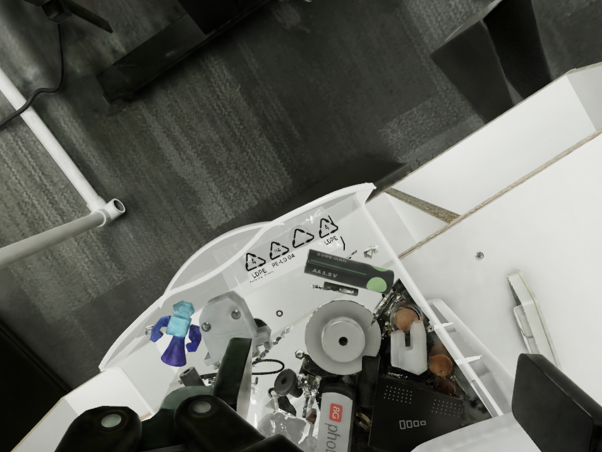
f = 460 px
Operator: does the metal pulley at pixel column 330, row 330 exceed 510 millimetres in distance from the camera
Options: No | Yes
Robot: No
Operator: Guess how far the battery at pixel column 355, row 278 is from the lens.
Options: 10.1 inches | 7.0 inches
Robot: 10.1 inches
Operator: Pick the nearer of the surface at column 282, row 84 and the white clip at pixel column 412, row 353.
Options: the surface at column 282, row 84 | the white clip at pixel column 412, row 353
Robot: the white clip at pixel column 412, row 353
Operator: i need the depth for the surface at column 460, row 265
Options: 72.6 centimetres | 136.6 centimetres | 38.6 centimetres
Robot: 38.6 centimetres
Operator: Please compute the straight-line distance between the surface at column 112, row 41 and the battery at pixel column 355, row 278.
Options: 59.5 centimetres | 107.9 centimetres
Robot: 107.9 centimetres
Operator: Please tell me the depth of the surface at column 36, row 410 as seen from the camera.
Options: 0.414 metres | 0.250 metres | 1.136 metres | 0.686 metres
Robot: 1.136 metres
